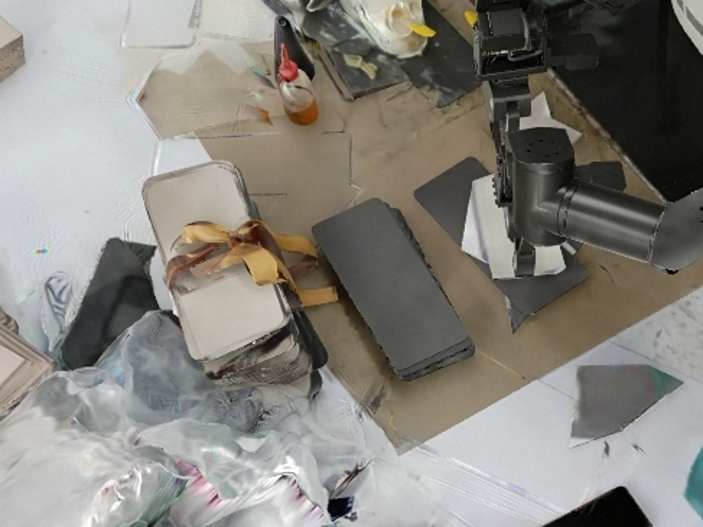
**Question:** Is the camera closer to the clear white plastic bag located at (243, 467) than to the glue bottle located at (305, 100)? Write 1 for yes and 0 for no.
**Answer:** 1

**Question:** I want to know how far the dark grey panel located at (455, 185) is from the camera. (in m)
**Answer:** roughly 3.04 m

**Question:** At what distance from the camera does pixel (436, 238) appear? (in m)
**Answer:** roughly 2.99 m

**Question:** What depth does the camera see pixel (635, 172) at? (in m)
**Answer:** roughly 3.02 m

